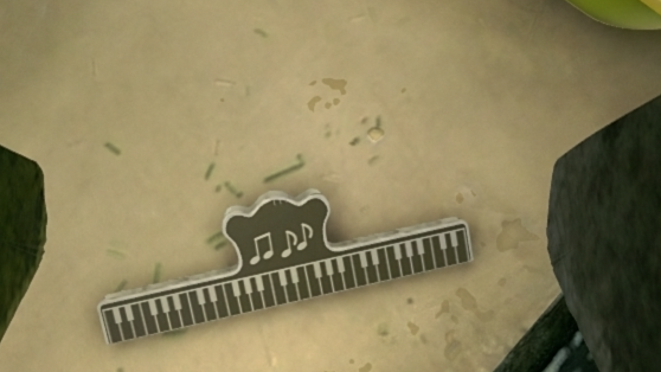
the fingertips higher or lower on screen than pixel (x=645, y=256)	Higher.
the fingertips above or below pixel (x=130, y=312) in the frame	Above.
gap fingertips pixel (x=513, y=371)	9.7 inches.
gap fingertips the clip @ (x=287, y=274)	8.6 inches.
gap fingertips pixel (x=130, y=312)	9.0 inches.
